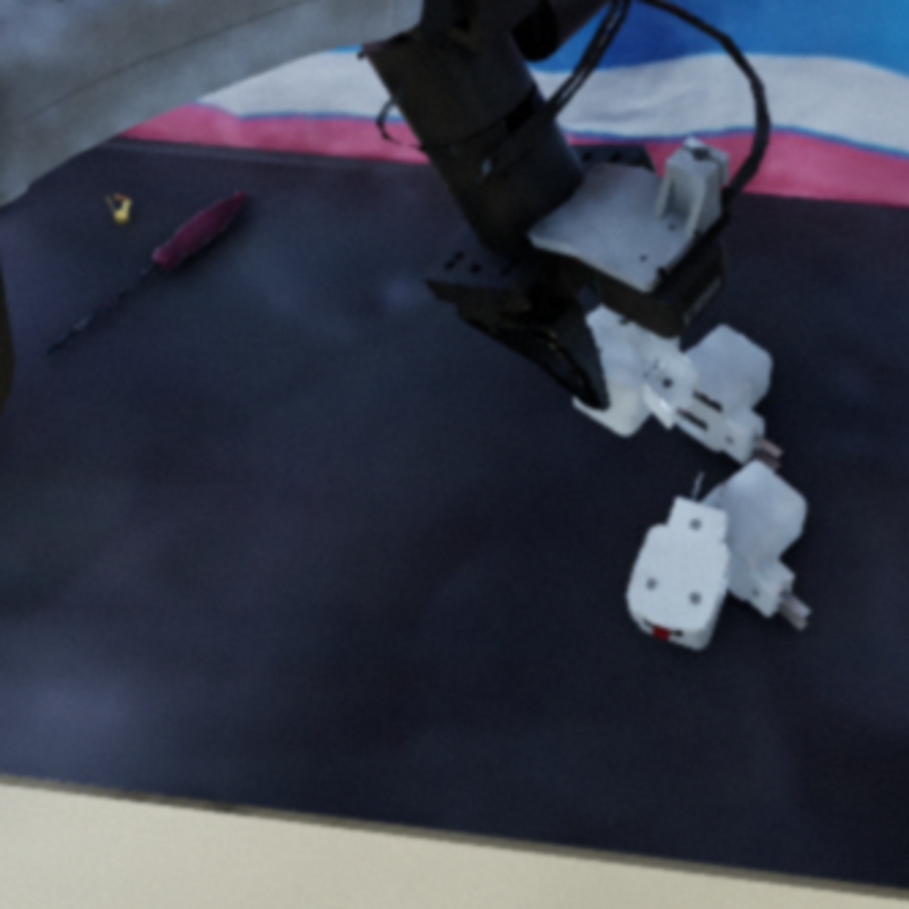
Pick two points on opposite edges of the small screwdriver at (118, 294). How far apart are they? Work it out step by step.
Actual span ≈ 15.4 cm
Edges: (43, 354), (245, 193)
Apparent span = √((245 - 43)² + (354 - 193)²) = 258 px
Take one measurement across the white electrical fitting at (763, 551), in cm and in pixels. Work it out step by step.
Actual span ≈ 7.6 cm
Edges: (759, 461), (767, 616)
Apparent span = √((767 - 759)² + (616 - 461)²) = 155 px
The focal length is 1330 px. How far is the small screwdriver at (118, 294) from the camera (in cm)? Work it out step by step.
Distance = focal length × actual span / apparent span = 1330 × 15.4 / 258 = 79.4 cm
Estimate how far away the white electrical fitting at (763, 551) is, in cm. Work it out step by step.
Distance = focal length × actual span / apparent span = 1330 × 7.6 / 155 = 65.2 cm
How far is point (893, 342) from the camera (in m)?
0.769
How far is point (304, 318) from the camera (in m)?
0.790
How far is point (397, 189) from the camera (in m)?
0.855
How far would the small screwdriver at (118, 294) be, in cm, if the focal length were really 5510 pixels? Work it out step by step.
Distance = focal length × actual span / apparent span = 5510 × 15.4 / 258 = 328.9 cm
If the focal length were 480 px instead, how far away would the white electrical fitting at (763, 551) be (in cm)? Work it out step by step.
Distance = focal length × actual span / apparent span = 480 × 7.6 / 155 = 23.5 cm
